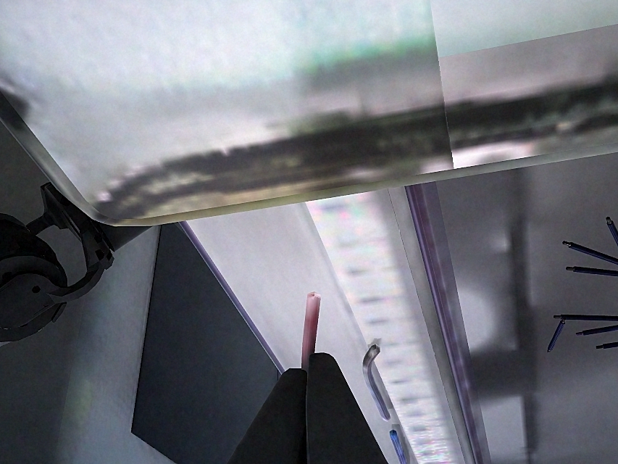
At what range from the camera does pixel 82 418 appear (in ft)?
2.159

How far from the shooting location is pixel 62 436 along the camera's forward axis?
0.636 meters

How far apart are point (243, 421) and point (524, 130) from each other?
0.963m

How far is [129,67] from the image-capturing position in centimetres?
7.6

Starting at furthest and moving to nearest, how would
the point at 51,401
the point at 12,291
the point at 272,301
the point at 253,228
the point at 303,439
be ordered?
the point at 51,401, the point at 12,291, the point at 272,301, the point at 253,228, the point at 303,439

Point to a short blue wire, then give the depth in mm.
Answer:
[591, 253], 227 mm

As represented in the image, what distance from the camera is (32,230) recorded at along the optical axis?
54.2 cm

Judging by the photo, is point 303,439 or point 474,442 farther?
point 474,442

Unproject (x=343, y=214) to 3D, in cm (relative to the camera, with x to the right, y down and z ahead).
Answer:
(0.6, -0.3, 12.9)

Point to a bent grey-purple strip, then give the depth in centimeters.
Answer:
(380, 401), 18.5 centimeters

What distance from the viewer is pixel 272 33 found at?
7.2 cm

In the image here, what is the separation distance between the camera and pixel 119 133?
8.4 centimetres

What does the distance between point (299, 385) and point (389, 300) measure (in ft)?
0.172

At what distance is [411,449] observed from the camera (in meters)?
0.221

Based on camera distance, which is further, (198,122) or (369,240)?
(369,240)

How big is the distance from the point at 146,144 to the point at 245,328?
0.998 meters

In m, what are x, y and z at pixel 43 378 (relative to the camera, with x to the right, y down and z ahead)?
(-0.223, 0.123, 0.662)

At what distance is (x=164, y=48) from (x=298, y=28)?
0.013 meters

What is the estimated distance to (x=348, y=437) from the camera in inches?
3.19

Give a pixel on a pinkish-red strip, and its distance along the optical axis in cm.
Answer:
(315, 306), 10.2 cm
